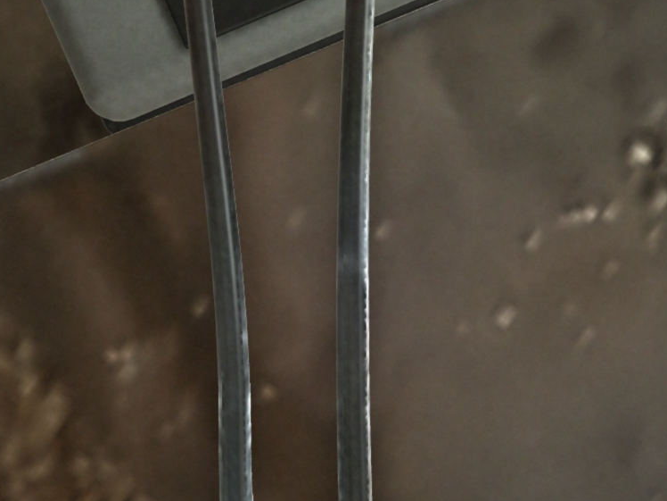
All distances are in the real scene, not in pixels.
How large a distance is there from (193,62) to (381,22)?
852 mm

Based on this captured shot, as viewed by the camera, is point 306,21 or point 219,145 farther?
point 306,21

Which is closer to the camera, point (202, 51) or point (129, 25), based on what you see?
point (202, 51)

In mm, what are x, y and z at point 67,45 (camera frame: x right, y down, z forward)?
(-307, -237, 885)

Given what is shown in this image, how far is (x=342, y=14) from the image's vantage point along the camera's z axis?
2.923ft

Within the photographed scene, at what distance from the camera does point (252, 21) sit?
2.865 ft

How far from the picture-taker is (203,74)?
0.161 m

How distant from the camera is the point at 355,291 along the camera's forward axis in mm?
165

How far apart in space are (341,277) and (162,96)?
0.785 metres

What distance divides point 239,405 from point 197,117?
63 mm

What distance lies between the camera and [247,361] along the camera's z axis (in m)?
0.168

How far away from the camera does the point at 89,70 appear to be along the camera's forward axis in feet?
2.884

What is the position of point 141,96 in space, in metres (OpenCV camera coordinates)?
(-0.223, -0.179, 0.891)

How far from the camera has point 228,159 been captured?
0.164m

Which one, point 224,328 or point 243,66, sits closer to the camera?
point 224,328

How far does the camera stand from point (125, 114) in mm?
906

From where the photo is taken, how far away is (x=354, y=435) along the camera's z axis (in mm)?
169

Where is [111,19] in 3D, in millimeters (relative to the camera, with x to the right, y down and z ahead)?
(-253, -263, 873)

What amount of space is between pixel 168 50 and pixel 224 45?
0.063 m
